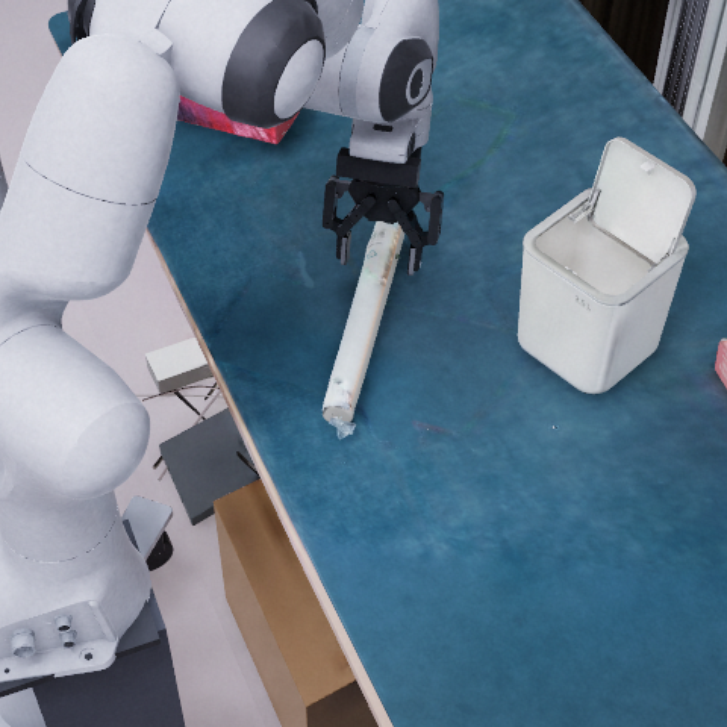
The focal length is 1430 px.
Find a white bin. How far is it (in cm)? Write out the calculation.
Position in the image: (568, 290)
Opposite edges: (563, 378), (637, 145)
Apparent size = √((637 − 563)² + (378 − 145)²) = 244 px
Real size ≈ 27.3 cm
Depth = focal length × real size ÷ apparent size = 1430 × 27.3 ÷ 244 = 160.0 cm
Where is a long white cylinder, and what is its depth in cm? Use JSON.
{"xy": [355, 344], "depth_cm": 161.7}
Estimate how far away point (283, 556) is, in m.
2.01
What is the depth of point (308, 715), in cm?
188.1
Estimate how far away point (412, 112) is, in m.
1.58
